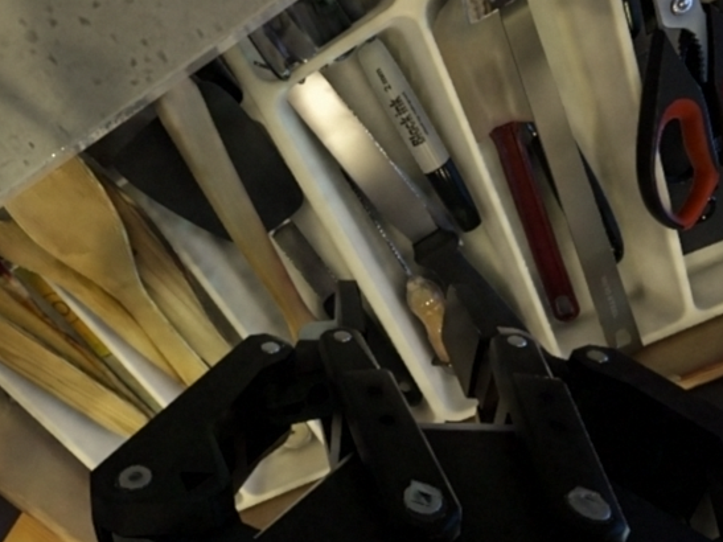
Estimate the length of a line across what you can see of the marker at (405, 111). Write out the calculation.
Actual size: about 13.8 cm
Edges: (366, 43), (474, 229)
Size in the image = sqrt((474 - 366)^2 + (229 - 43)^2) = 215 px
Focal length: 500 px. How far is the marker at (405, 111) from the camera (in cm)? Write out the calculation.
Distance from the camera = focal length * actual size / size in the image = 500 * 13.8 / 215 = 32.1 cm
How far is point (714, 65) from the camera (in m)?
0.27
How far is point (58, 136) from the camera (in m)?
0.19
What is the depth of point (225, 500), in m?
0.08
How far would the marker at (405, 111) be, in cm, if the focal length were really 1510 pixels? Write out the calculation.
Distance from the camera = focal length * actual size / size in the image = 1510 * 13.8 / 215 = 96.9 cm
